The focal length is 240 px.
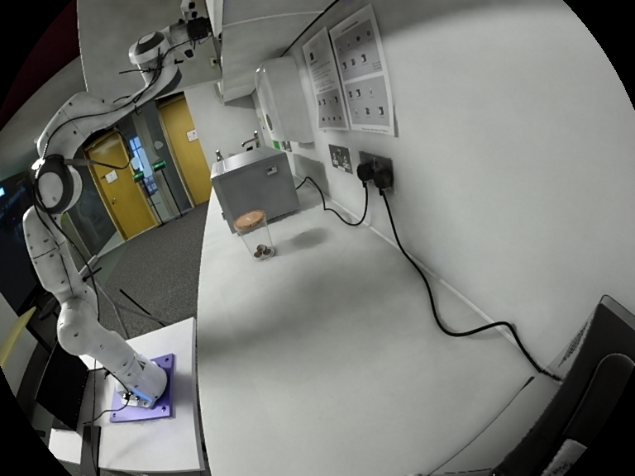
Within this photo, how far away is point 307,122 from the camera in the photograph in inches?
33.32

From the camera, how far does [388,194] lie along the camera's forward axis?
57.0 centimetres

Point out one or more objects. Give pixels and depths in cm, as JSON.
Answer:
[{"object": "double wall socket", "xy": [383, 161], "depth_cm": 52.5}, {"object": "clear container", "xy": [261, 247], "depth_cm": 68.4}, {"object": "towel dispenser", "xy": [283, 117], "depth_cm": 80.5}, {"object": "silver microwave", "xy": [268, 179], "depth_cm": 84.2}, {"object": "laptop", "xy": [81, 363], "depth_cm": 54.0}]

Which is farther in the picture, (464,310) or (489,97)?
(464,310)

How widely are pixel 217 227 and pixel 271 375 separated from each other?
31.71 inches

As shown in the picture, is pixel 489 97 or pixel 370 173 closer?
pixel 489 97

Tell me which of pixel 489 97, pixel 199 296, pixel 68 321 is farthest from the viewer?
pixel 199 296

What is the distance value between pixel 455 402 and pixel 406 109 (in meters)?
0.51

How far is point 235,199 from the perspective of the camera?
82.3 centimetres

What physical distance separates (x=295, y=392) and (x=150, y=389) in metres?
0.52

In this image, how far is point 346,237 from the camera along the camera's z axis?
2.357 feet

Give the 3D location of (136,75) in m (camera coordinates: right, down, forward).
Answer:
(-0.680, -0.611, 0.548)

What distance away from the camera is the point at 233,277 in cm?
67.3

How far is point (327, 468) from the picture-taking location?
0.22 meters

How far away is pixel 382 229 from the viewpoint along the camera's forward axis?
2.200 ft

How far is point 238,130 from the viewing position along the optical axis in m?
1.91

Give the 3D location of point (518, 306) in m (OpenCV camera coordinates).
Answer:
(0.337, 0.115, 0.283)

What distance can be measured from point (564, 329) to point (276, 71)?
1.05 metres
